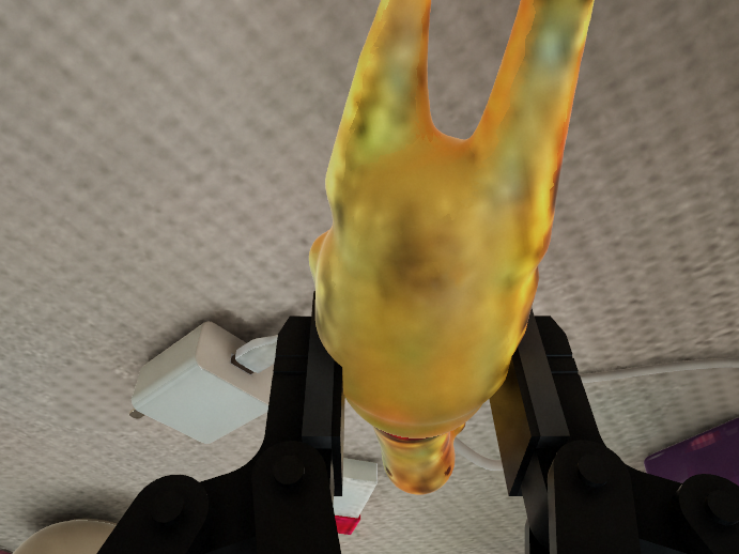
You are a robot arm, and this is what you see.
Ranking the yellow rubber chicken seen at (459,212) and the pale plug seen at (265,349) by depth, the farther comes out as the pale plug.
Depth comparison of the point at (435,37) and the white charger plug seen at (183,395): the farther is the white charger plug seen at (183,395).
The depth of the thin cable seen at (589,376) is 12.2 inches.
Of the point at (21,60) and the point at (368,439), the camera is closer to the point at (21,60).
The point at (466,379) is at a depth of 4.3 inches.
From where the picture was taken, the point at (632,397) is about 12.9 inches away.
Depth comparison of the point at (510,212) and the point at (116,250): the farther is the point at (116,250).
